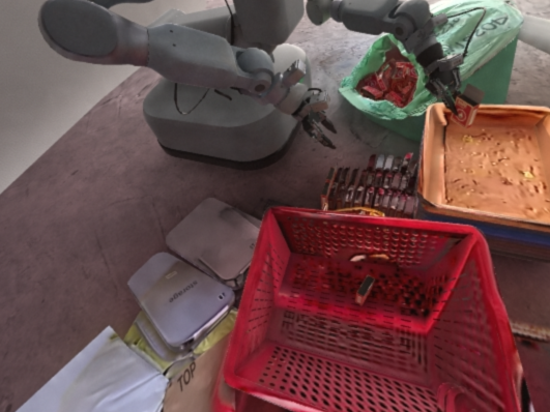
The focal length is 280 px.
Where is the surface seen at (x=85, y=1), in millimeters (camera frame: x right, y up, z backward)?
(-293, 318, -436)

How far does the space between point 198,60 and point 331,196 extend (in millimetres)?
557

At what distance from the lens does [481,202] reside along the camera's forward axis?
720mm

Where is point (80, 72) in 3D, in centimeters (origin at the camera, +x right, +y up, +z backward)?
(-108.8, 74.7, -158.0)

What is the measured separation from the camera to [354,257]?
82.3cm

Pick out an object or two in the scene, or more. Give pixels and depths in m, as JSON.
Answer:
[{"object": "red basket", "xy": [450, 257], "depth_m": 0.692}, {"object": "lilac case", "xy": [161, 282], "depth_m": 0.837}, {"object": "orange tray", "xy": [536, 184], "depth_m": 0.721}]

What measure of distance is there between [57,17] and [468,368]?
95.3cm

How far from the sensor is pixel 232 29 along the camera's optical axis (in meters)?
0.823

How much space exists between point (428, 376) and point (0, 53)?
1995mm

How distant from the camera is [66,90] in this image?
5.023 feet

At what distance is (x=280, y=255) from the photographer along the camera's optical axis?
829 mm

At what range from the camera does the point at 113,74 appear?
1764 millimetres

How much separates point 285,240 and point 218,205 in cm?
31.0

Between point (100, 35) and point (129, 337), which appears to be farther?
point (129, 337)

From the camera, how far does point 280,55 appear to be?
3.573 ft

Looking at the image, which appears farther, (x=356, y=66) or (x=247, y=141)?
(x=356, y=66)

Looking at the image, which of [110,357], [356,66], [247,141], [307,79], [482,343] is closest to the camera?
[482,343]

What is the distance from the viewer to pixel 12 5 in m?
1.266
